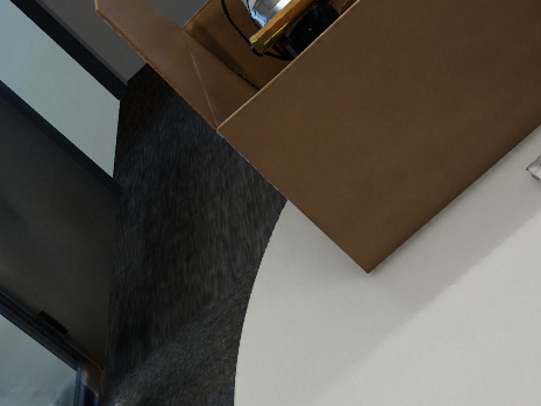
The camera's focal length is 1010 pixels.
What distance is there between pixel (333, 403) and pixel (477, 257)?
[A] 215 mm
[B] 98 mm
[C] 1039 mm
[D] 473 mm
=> A
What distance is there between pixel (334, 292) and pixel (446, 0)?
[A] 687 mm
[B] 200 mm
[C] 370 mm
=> C
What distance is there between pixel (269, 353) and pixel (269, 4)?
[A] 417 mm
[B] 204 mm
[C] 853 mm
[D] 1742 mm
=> A
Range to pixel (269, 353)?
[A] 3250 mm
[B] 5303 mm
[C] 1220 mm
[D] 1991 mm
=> C
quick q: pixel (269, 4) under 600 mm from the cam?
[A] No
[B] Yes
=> A
